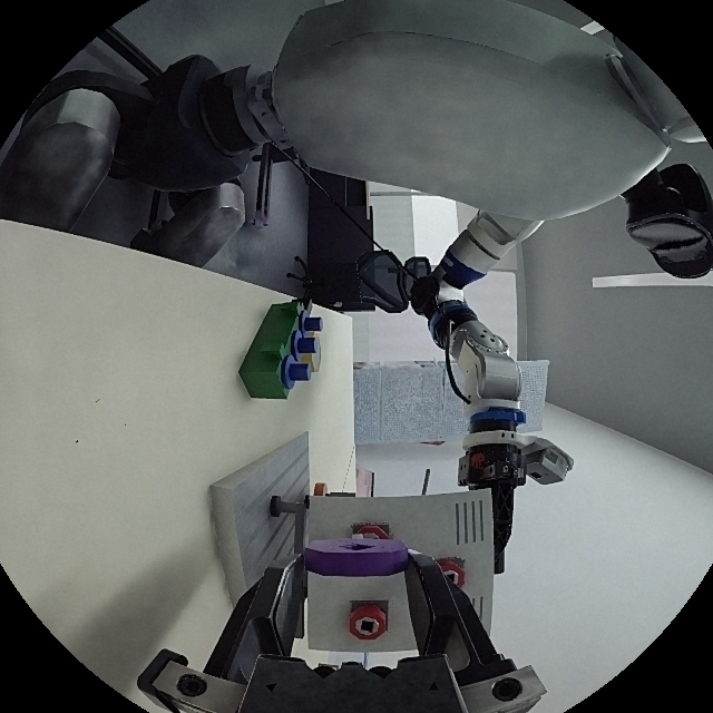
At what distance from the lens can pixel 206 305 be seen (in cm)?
13.3

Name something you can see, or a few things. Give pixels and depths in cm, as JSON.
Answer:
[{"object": "holder", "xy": [267, 384], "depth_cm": 17.4}, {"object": "red octagonal cylinder", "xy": [368, 618], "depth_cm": 12.0}, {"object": "blue flanged cylinder", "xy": [292, 368], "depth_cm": 17.8}]

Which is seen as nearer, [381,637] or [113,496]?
[113,496]

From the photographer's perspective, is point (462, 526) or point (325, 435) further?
point (325, 435)

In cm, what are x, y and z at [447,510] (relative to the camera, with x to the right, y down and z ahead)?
(6.2, 10.5, 16.7)

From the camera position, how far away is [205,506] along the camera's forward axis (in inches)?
4.71

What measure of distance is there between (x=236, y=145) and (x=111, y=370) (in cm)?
22.6

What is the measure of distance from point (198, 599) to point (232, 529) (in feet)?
0.155

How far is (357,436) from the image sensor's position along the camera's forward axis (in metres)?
1.716

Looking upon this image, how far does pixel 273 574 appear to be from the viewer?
72mm

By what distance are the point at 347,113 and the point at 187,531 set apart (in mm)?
251

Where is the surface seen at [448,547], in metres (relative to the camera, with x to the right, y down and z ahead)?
(0.062, 0.128, 0.154)

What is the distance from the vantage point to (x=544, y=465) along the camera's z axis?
0.711 feet

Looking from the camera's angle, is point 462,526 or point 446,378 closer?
point 462,526

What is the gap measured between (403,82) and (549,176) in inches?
4.38

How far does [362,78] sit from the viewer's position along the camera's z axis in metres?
0.103

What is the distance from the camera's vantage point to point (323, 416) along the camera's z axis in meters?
0.429

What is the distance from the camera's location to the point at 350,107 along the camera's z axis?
0.127 m
